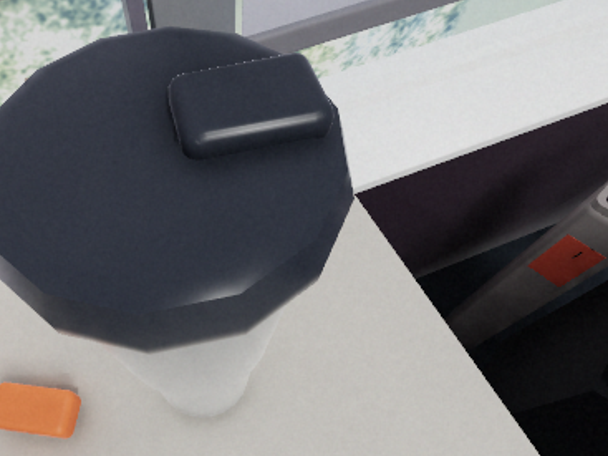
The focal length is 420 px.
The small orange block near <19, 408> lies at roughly 8.1 inches from the camera.
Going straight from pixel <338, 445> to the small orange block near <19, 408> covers 7.9 inches.
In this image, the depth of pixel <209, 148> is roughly 3.6 inches.
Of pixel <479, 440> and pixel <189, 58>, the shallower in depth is pixel <189, 58>.
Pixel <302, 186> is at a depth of 3.7 inches.
